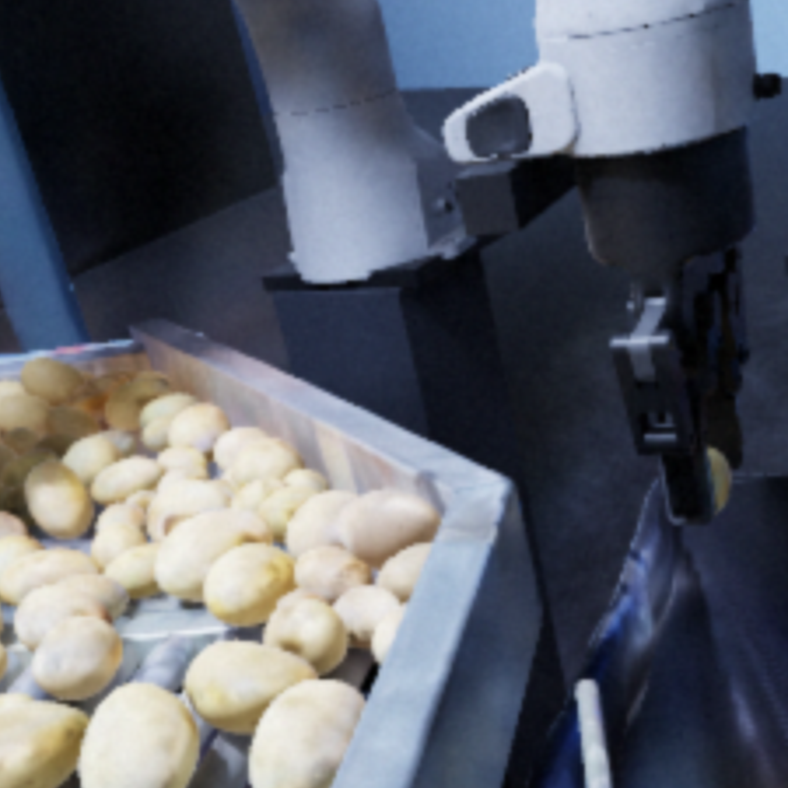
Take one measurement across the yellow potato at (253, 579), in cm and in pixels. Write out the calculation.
True size ≈ 4.5 cm
Endpoints: (217, 616), (283, 550)
Size in pixels = √((283 − 217)² + (616 − 550)²) = 93 px
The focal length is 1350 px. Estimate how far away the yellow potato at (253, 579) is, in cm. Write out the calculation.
Distance = focal length × true size / size in pixels = 1350 × 4.5 / 93 = 65.3 cm
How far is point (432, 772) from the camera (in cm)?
43.9
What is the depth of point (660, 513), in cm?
80.8
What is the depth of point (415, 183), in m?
1.162
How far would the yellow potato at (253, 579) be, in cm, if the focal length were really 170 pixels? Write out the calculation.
Distance = focal length × true size / size in pixels = 170 × 4.5 / 93 = 8.2 cm
